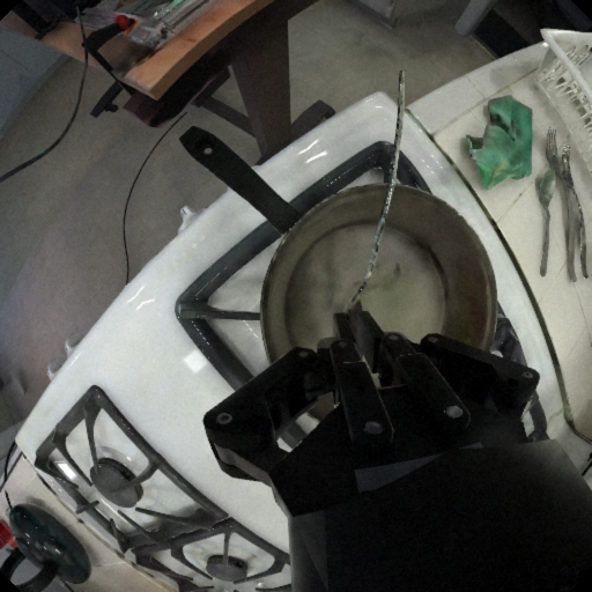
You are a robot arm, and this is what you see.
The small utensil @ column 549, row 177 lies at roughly 21.5 cm from the camera.
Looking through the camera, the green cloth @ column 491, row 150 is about 18.3 cm away.
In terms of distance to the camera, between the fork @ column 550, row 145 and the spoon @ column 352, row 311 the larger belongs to the fork.
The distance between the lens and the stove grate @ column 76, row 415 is 24.9 cm.
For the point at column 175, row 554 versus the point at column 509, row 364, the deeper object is the point at column 175, row 554.
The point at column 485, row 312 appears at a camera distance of 16.8 cm.
